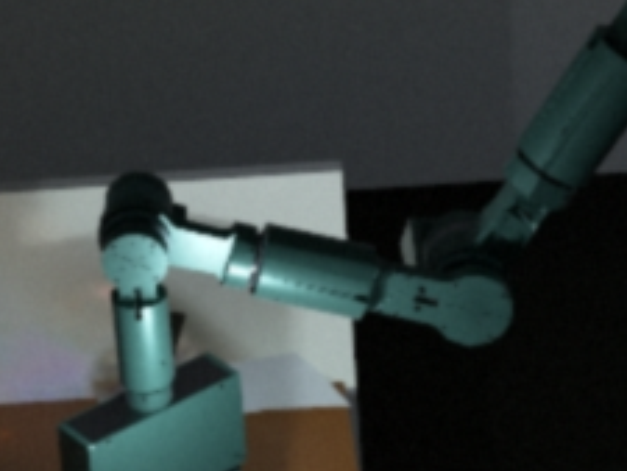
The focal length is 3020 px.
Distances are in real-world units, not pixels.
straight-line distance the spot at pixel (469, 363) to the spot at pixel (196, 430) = 6 feet
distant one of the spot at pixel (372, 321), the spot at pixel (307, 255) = the spot at pixel (372, 321)
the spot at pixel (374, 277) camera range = 8 feet
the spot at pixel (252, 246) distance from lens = 8 feet
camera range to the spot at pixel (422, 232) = 8 feet
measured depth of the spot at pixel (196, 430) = 8 feet
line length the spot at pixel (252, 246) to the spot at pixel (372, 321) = 7 feet
